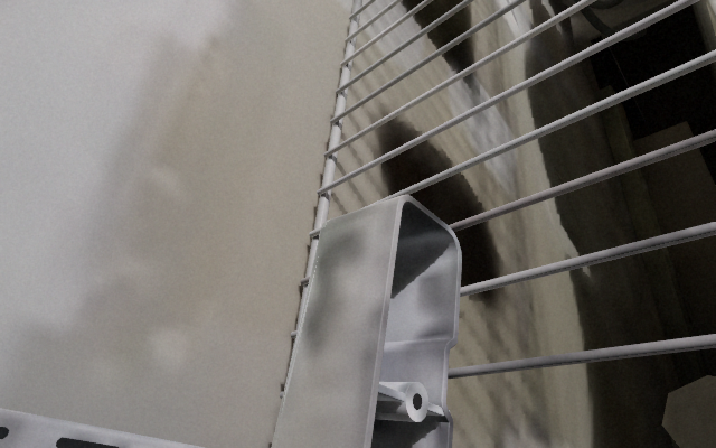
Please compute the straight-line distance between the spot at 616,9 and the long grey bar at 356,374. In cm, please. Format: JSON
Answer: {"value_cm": 144.8}
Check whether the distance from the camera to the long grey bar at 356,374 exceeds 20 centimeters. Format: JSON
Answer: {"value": false}
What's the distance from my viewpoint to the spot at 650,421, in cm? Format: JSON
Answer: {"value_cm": 70.1}
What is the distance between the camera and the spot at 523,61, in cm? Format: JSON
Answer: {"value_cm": 83.2}
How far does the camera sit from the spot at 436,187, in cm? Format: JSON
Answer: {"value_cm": 40.2}
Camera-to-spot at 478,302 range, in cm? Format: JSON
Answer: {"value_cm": 39.1}
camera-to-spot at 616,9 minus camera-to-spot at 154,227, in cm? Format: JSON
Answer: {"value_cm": 102.6}
